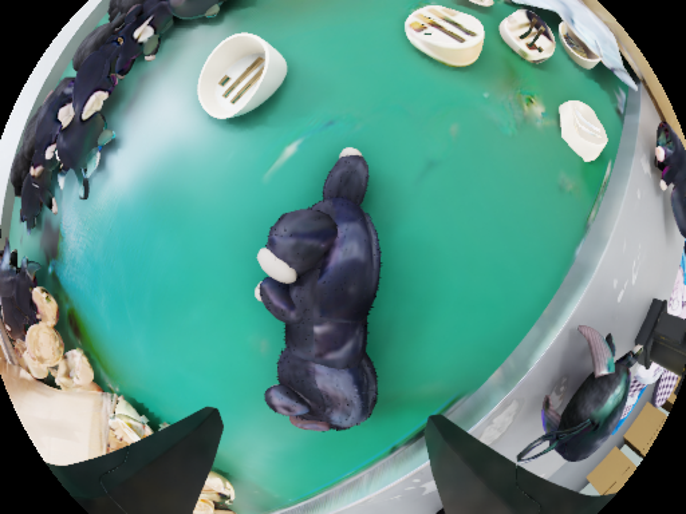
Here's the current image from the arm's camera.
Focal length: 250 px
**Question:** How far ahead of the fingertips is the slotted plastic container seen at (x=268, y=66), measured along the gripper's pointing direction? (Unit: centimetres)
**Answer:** About 5.8 cm

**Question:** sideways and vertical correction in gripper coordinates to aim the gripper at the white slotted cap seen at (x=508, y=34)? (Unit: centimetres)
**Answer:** Right by 14.2 cm, up by 23.1 cm

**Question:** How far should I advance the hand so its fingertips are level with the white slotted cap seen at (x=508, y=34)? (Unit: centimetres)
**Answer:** About 7.2 cm

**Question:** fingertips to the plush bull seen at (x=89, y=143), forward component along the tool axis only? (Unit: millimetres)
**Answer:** About 66 mm

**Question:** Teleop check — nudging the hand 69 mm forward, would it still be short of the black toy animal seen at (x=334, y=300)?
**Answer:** Nope

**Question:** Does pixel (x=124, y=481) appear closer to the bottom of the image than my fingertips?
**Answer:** Yep

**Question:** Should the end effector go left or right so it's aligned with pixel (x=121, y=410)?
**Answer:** Left

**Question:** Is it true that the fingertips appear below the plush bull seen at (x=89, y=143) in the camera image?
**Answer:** Yep

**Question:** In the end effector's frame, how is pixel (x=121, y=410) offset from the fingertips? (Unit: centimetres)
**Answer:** Left by 20.7 cm, down by 9.9 cm, forward by 6.0 cm

